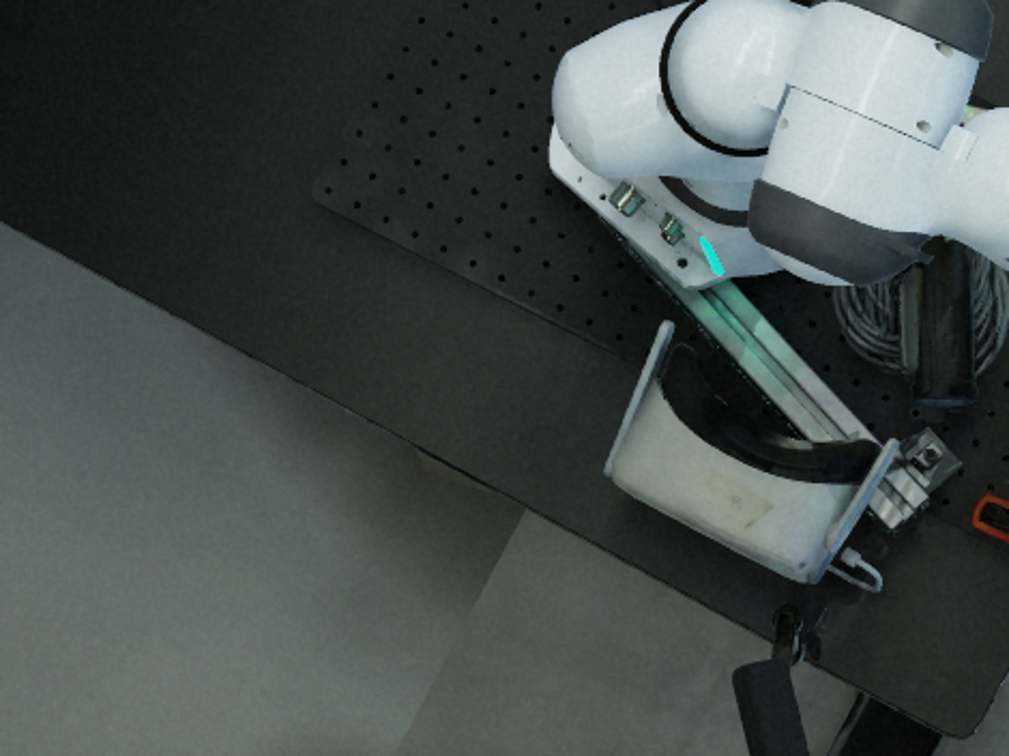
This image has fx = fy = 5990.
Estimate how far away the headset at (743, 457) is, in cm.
444.6
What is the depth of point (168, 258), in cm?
457.4
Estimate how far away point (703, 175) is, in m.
4.21
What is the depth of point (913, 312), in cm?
447.3
